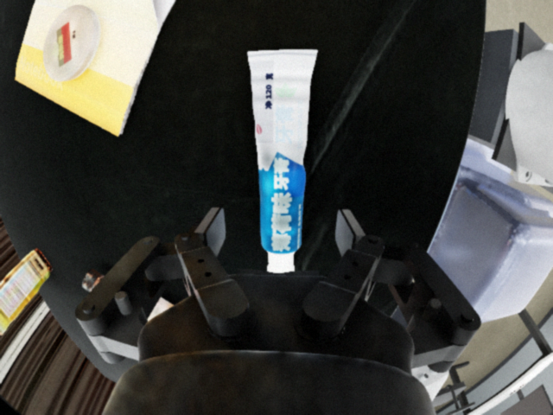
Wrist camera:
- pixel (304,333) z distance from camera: 0.061 meters
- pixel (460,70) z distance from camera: 0.155 meters
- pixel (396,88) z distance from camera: 0.172 meters
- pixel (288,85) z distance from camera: 0.166 meters
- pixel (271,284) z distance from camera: 0.083 meters
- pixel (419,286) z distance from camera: 0.082 meters
